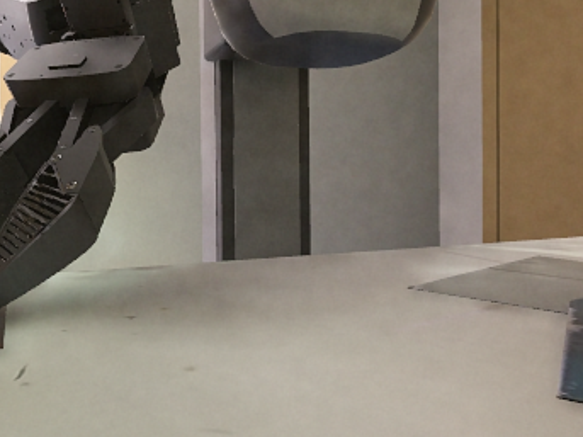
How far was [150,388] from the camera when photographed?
0.105 meters

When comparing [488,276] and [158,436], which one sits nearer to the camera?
[158,436]

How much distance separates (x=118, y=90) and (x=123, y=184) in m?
1.834

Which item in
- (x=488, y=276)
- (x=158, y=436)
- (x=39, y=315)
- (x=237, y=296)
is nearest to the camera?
(x=158, y=436)

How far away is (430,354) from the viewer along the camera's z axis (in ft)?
0.467

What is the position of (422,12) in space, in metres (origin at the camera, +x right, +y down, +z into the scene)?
(0.125, -0.210, 0.463)

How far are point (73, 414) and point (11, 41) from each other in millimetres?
368

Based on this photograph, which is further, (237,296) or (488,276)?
(488,276)

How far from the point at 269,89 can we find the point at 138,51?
16.28 inches

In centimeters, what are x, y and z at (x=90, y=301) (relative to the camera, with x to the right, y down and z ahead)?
(-8.7, 3.6, 17.4)

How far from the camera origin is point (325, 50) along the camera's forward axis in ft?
1.602

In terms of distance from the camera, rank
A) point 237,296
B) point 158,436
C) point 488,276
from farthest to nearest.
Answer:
point 488,276 > point 237,296 > point 158,436

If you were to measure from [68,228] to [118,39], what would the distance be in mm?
135

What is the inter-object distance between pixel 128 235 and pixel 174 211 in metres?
0.250

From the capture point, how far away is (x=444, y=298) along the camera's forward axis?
8.24 inches

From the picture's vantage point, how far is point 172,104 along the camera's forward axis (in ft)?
6.533

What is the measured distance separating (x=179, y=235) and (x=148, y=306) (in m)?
1.955

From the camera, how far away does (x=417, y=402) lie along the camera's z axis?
0.367ft

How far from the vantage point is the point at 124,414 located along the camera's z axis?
0.304 feet

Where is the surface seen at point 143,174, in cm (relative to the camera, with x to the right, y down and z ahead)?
(-71.7, -21.1, 194.8)

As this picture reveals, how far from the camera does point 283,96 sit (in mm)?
634

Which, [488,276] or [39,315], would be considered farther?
[488,276]

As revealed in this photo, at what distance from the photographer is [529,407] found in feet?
0.376
